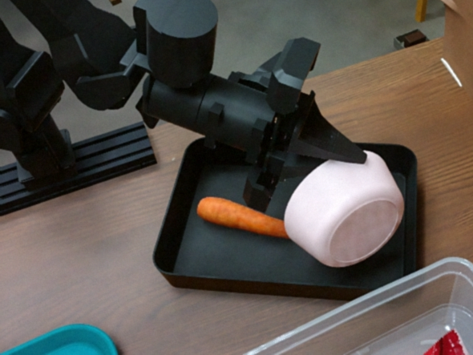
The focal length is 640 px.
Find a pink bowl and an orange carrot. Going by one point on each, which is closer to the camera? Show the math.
Pink bowl: at (354, 198), depth ≈ 56.5 cm
Orange carrot: at (220, 213), depth ≈ 70.4 cm
Compare the depths: 56.5 < 70.4
Closer: pink bowl
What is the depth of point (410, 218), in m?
0.683
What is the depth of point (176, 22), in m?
0.507
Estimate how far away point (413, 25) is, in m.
2.088
